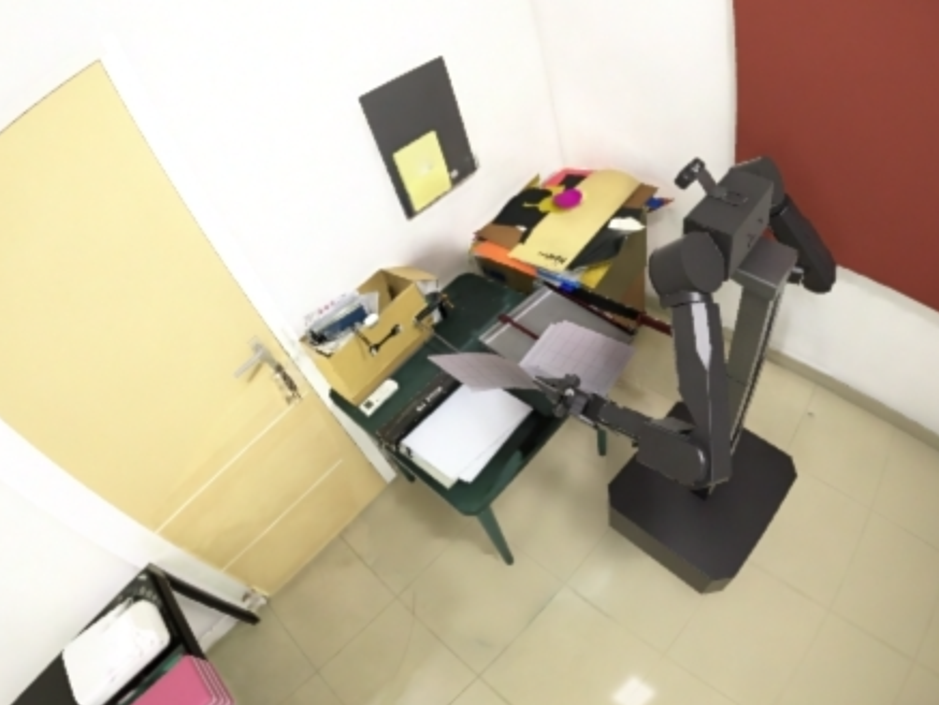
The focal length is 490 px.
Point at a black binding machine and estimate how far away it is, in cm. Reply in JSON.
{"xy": [420, 411], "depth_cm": 144.5}
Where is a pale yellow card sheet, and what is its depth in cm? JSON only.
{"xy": [557, 231], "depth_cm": 183.1}
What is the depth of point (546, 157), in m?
2.193
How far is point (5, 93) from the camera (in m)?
0.721
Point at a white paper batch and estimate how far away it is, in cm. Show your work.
Pixel: (448, 433)
Edge pixels: (425, 460), (501, 393)
Size in the image = √((501 - 425)² + (460 - 393)²) = 101 px
Physical size ≈ 31.1 cm
Distance from the camera = focal length · physical size / size in the image = 490 · 31.1 / 101 = 150.9 cm
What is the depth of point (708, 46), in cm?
132.0
